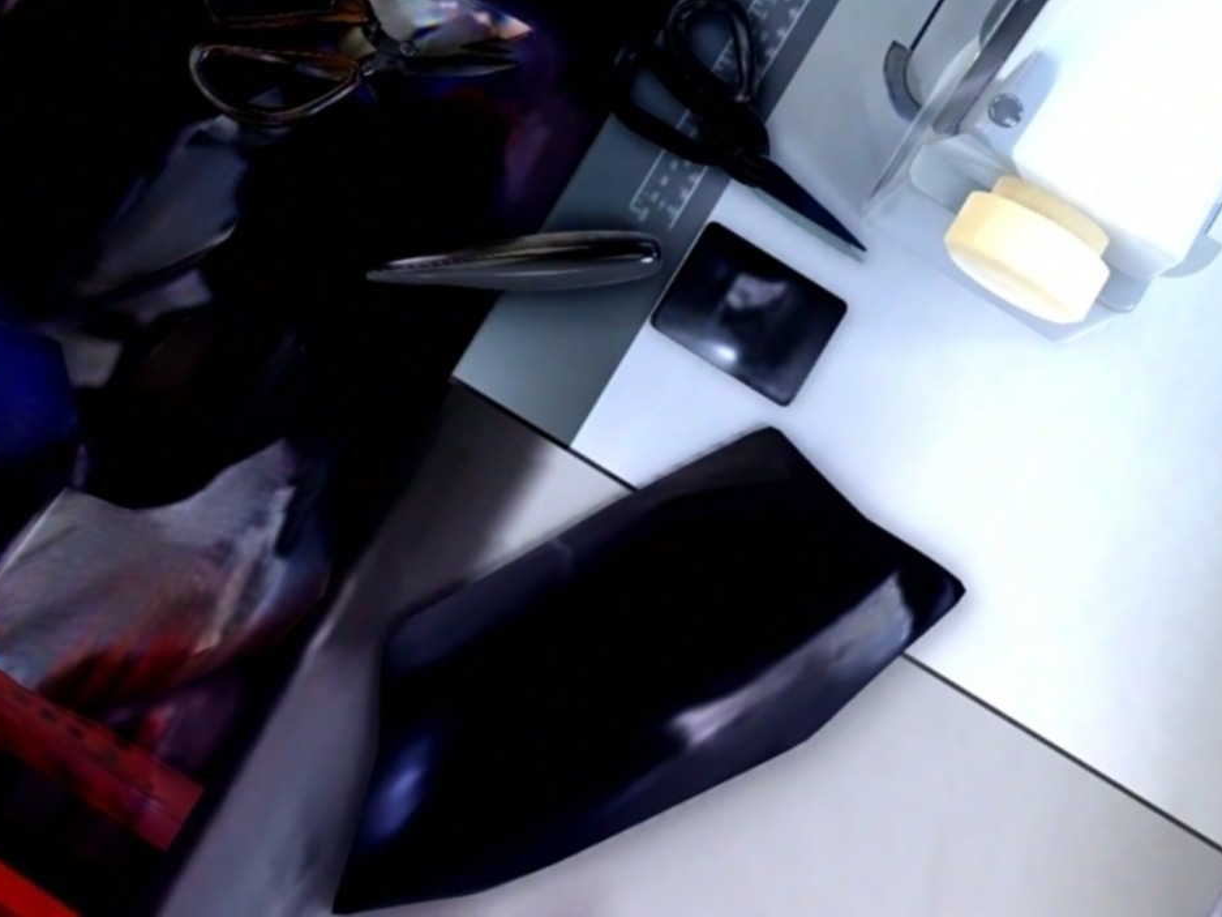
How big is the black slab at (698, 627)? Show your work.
Physical size ≈ 29.8 cm
Edge pixels: (364, 799), (887, 531)
Apparent size = sqrt((887 - 364)^2 + (799 - 531)^2) = 588 px
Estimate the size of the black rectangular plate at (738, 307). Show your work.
Physical size ≈ 8.5 cm
Edge pixels: (678, 270), (819, 357)
Apparent size = sqrt((819 - 678)^2 + (357 - 270)^2) = 166 px
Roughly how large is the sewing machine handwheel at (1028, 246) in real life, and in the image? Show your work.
Physical size ≈ 7.5 cm
Edge pixels: (962, 207), (1100, 289)
Apparent size = sqrt((1100 - 962)^2 + (289 - 207)^2) = 161 px
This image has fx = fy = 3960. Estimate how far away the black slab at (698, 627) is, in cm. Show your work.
Depth = focal length * physical size / apparent size = 3960 * 29.8 / 588 = 200.7 cm
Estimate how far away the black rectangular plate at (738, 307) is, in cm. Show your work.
Depth = focal length * physical size / apparent size = 3960 * 8.5 / 166 = 202.8 cm
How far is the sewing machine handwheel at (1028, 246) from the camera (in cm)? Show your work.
Depth = focal length * physical size / apparent size = 3960 * 7.5 / 161 = 184.5 cm
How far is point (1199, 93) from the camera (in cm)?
183.8
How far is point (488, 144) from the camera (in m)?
2.354
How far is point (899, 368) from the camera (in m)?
2.045
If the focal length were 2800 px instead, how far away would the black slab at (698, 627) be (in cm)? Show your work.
Depth = focal length * physical size / apparent size = 2800 * 29.8 / 588 = 141.9 cm
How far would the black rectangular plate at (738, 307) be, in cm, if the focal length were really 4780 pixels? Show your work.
Depth = focal length * physical size / apparent size = 4780 * 8.5 / 166 = 244.8 cm
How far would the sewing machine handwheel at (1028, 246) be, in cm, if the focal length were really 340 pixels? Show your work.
Depth = focal length * physical size / apparent size = 340 * 7.5 / 161 = 15.8 cm
